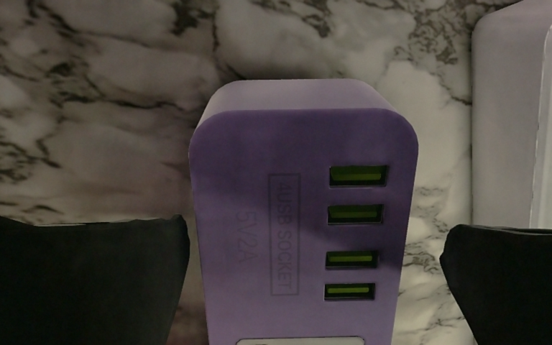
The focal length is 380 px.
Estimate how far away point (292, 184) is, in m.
0.083
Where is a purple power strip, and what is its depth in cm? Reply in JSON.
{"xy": [337, 164], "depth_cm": 8.1}
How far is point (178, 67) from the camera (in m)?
0.101
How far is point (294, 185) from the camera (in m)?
0.083
